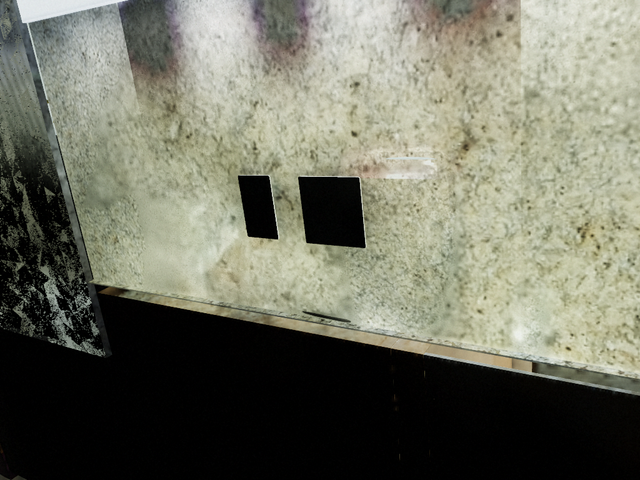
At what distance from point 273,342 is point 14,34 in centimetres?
84.9

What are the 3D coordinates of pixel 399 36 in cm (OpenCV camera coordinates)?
(10.8, -27.5, 76.2)

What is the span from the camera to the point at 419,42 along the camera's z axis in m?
0.751

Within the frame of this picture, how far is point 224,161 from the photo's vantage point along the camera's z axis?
1000mm

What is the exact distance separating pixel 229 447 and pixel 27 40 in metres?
0.969

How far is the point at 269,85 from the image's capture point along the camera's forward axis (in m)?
0.898

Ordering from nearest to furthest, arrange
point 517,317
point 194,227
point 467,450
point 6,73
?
point 517,317 → point 467,450 → point 194,227 → point 6,73

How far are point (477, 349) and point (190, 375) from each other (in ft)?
2.235

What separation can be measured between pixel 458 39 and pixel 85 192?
87.9 cm

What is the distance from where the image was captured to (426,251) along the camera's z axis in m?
0.847

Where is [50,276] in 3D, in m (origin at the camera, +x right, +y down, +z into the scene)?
(-0.684, 0.093, 1.429)

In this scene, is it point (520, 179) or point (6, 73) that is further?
point (6, 73)

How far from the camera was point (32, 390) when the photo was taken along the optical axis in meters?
1.707

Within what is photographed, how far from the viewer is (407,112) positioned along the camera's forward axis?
0.791 m

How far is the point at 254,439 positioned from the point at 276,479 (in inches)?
3.93

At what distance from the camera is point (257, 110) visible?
3.041ft

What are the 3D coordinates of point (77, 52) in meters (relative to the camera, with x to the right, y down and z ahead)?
(-0.478, -0.370, 1.110)

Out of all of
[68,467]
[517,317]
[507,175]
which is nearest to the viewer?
[507,175]

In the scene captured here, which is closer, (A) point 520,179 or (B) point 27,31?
(A) point 520,179

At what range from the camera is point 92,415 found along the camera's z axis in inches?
61.49

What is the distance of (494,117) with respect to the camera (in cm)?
73.1

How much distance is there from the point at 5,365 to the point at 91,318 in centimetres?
58.2
